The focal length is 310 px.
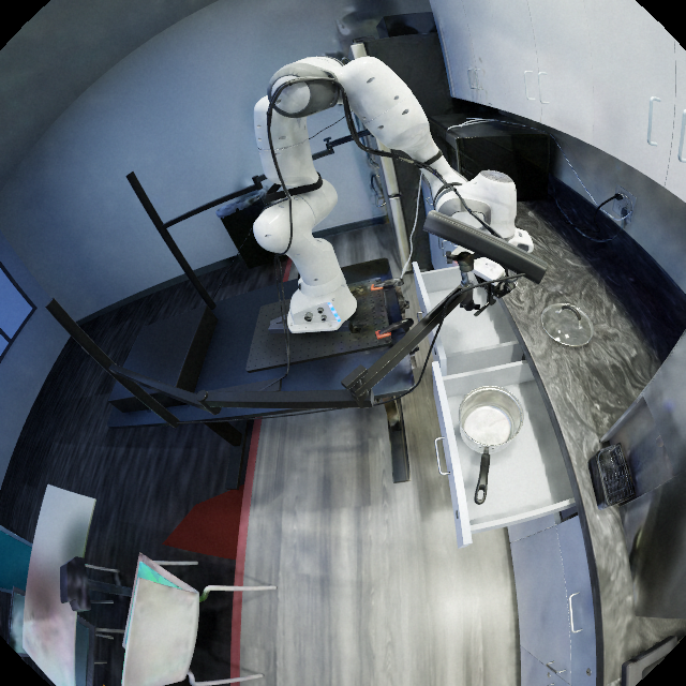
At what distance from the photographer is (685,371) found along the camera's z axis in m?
0.24

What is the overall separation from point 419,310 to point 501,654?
210.9cm

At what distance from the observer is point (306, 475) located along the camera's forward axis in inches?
61.36

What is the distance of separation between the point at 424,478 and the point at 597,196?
1.50m

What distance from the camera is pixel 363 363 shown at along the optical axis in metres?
0.84

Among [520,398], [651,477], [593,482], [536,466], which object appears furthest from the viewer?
[520,398]

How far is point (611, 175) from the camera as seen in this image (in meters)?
0.72

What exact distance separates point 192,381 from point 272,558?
3.357 feet

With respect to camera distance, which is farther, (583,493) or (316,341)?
(316,341)

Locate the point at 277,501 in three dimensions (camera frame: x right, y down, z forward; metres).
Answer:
(-0.353, 0.848, 1.492)

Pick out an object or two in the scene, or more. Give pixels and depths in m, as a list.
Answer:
- glass pot lid [576, 331]: 0.674 m
- chair [154, 590]: 0.638 m
- cupboard door [531, 569]: 0.712 m

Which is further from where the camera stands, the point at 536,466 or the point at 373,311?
the point at 373,311

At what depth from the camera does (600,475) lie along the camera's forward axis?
1.398ft

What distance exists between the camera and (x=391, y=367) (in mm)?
395

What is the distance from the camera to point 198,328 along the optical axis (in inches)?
41.29

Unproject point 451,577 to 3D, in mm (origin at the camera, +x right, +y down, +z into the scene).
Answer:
(476, 1025, 1030)

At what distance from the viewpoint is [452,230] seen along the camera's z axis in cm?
37.3

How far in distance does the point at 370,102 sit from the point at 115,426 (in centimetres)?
132.4
